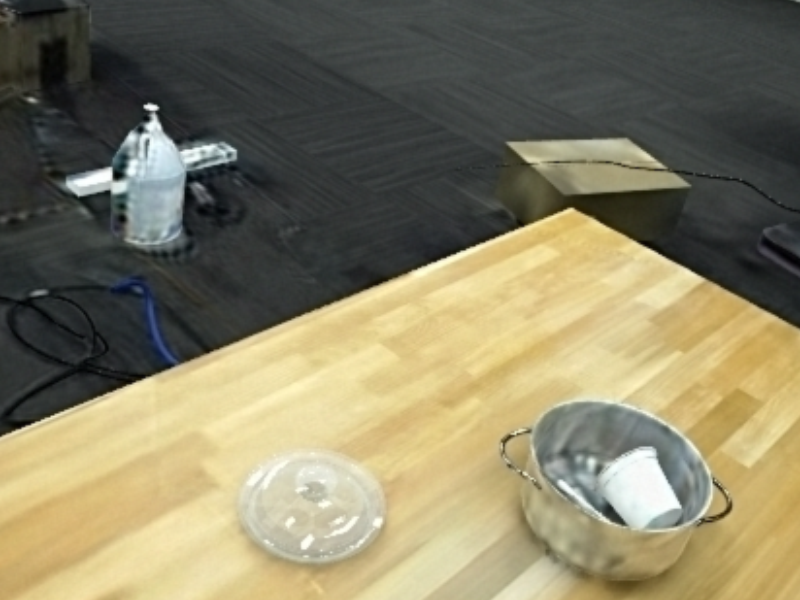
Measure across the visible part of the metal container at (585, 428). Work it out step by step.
True size ~ 12.5 cm
Edge pixels: (554, 406), (669, 565)
Size in pixels = sqrt((669 - 554)**2 + (565 - 406)**2) = 196 px
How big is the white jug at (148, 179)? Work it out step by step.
True size ~ 33.5 cm
Edge pixels: (148, 104), (148, 244)
Size in pixels = 244 - 104 = 140 px
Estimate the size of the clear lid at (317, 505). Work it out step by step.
True size ~ 9.2 cm
Edge pixels: (237, 505), (385, 505)
Size in pixels = 385 - 237 = 148 px
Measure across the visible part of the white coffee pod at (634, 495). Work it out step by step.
True size ~ 4.1 cm
Edge pixels: (611, 506), (667, 481)
Size in pixels = sqrt((667 - 611)**2 + (506 - 481)**2) = 61 px
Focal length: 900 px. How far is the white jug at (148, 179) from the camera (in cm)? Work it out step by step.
Depth = focal length * true size / size in pixels = 900 * 33.5 / 140 = 215.4 cm
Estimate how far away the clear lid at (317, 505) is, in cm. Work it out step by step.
Depth = focal length * true size / size in pixels = 900 * 9.2 / 148 = 55.9 cm
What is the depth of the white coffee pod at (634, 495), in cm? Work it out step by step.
Depth = focal length * true size / size in pixels = 900 * 4.1 / 61 = 60.5 cm
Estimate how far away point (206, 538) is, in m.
0.540
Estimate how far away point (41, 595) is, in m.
0.488
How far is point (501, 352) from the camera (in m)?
0.764
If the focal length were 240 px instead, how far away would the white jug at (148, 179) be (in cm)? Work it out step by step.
Depth = focal length * true size / size in pixels = 240 * 33.5 / 140 = 57.4 cm
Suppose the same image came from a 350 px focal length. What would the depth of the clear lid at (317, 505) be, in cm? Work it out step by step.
Depth = focal length * true size / size in pixels = 350 * 9.2 / 148 = 21.8 cm
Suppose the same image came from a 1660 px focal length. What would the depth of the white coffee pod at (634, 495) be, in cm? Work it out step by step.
Depth = focal length * true size / size in pixels = 1660 * 4.1 / 61 = 111.6 cm
